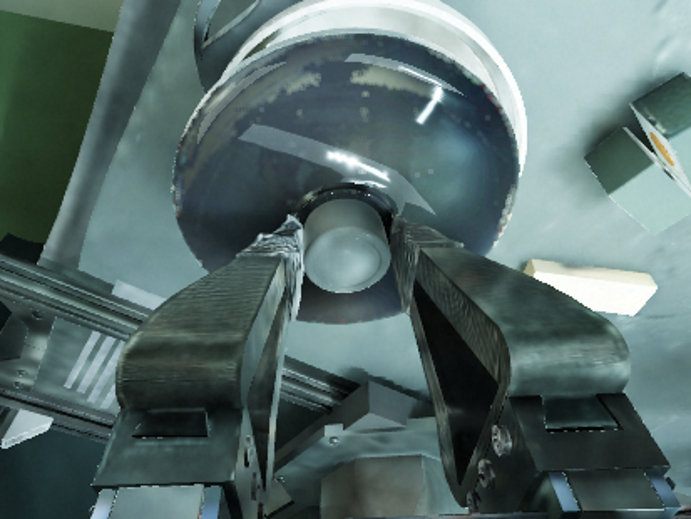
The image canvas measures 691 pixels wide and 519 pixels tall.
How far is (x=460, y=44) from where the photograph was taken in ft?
0.62

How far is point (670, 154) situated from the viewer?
20.0 centimetres

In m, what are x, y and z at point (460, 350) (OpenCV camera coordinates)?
(0.029, 0.023, 0.116)

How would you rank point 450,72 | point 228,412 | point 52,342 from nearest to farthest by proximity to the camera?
point 228,412, point 450,72, point 52,342

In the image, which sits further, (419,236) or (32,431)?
(32,431)

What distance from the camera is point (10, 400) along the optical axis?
0.39m

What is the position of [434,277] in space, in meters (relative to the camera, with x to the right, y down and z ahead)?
(0.020, 0.004, 0.108)

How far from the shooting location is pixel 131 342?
2.83 inches

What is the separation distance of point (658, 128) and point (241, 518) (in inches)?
8.28

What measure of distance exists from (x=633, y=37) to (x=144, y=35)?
205 millimetres

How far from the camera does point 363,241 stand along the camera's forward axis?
13.1 cm

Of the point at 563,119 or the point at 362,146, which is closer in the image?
the point at 362,146

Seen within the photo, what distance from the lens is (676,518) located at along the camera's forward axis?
0.216 ft

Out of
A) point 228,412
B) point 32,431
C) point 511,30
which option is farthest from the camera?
point 32,431

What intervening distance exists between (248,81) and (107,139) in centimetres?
14.8

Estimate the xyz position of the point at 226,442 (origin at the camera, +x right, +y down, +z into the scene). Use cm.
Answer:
(-1.8, 2.7, 6.8)

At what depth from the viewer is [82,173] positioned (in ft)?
0.80

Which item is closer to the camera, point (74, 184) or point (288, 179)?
point (288, 179)

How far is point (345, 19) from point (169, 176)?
122mm

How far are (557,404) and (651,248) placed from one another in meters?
0.25

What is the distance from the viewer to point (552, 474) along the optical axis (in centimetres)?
6.5

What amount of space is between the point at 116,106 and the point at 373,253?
6.38 inches

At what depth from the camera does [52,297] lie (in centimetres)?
28.5
